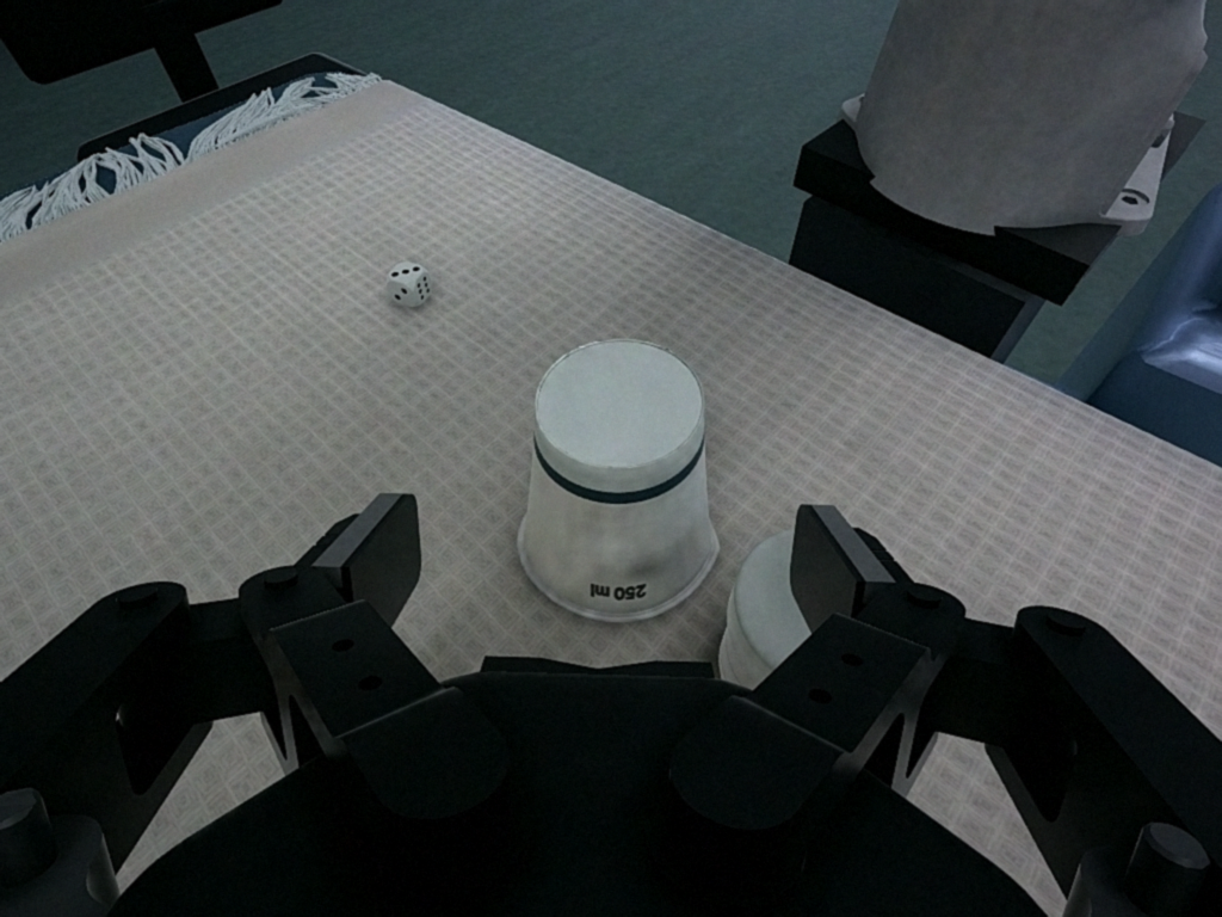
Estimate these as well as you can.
the white cup, width
I need it in cm. Use a full sentence. Answer: The white cup has a width of 5.6 centimetres.
What's the range from the camera to the white cup? I need it in cm. Use a full sentence. Answer: In this image, the depth of the white cup is roughly 18.5 centimetres.
